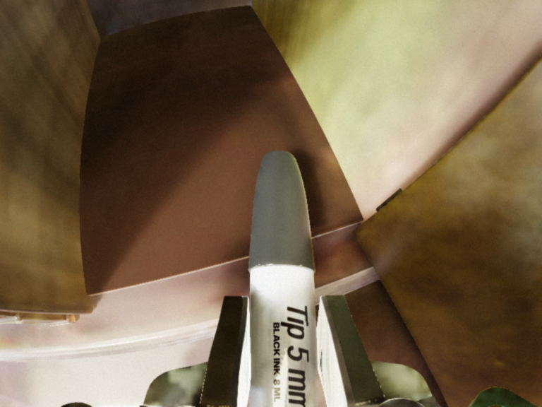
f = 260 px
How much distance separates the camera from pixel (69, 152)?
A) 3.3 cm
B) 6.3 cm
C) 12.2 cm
C
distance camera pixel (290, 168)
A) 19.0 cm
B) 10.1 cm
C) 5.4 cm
B
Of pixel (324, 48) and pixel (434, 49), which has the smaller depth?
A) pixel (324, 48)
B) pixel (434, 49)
B
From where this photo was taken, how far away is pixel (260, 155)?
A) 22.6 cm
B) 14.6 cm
B
